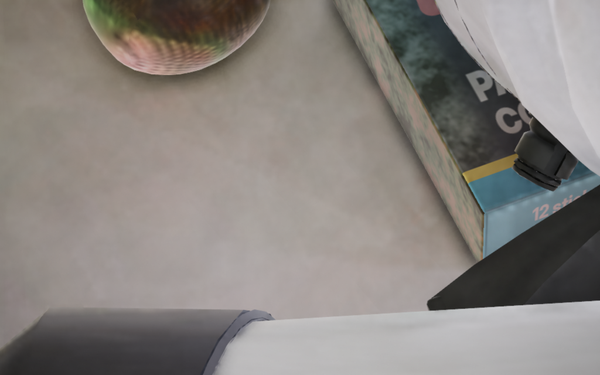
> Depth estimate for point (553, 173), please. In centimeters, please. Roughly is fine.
29 cm.
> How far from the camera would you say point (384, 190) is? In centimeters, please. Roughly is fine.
44 cm.
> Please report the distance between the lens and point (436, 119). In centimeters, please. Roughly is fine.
41 cm.
